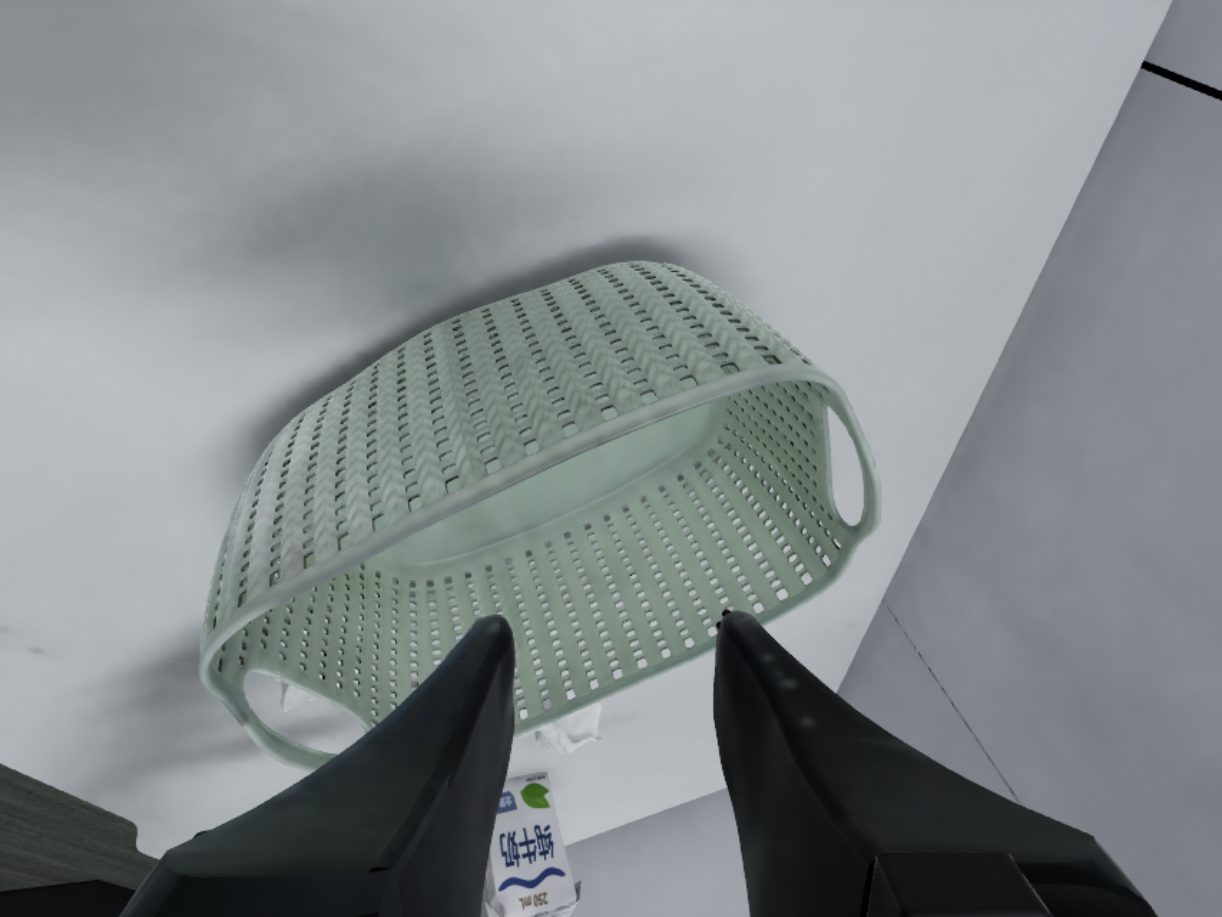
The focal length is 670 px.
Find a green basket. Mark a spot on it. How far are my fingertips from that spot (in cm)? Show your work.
Where the fingertips would meet: at (612, 657), depth ≈ 12.4 cm
Green basket: at (547, 403), depth ≈ 18.2 cm
Forward = object depth − fingertip depth = 18.2 − 12.4 = 5.8 cm
Right of the fingertips ≈ -1.6 cm
Down from the fingertips ≈ -5.2 cm
Straight-line distance = √(forward² + right² + down²) = √(5.8² + (-1.6)² + (-5.2)²) = 8.0 cm
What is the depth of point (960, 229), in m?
0.29
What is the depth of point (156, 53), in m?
0.17
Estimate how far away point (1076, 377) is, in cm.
32.3
